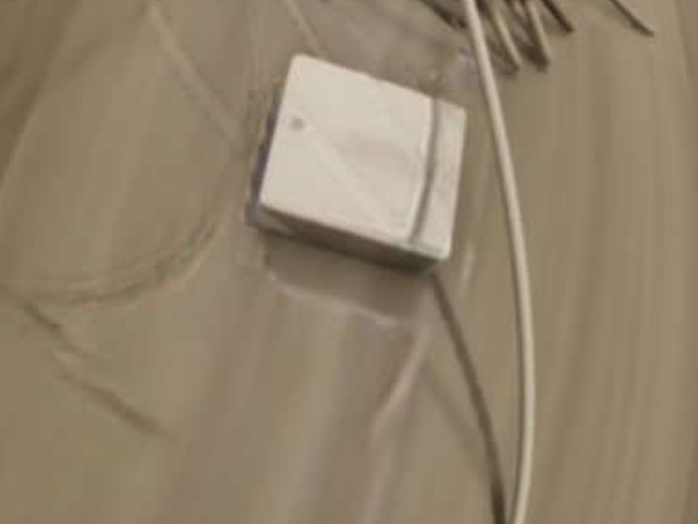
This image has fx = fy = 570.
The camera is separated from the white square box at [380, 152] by 16.1cm.
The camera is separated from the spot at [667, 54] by 24.3cm.
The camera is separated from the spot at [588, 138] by 20.7cm.
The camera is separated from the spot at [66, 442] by 13.0cm.
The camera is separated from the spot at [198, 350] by 14.6cm.
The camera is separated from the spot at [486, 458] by 15.7cm.
